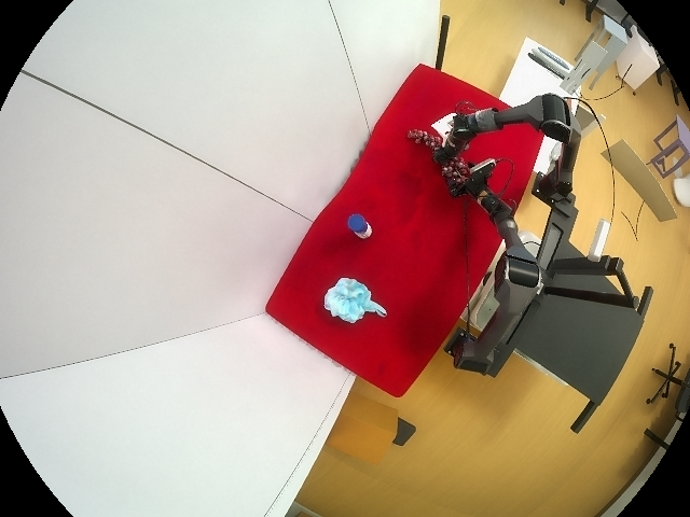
camera range to pixel (273,275) ... 86 cm
nearest pick (pixel (84,332), pixel (565,181)) ... pixel (84,332)
distance from the light blue bath puff at pixel (355,298) to pixel (565,181) ... 72 cm
camera distance difference pixel (423,375) vs the light blue bath puff at pixel (355,298) ... 76 cm
depth diff pixel (376,183) - pixel (364,55) ... 32 cm
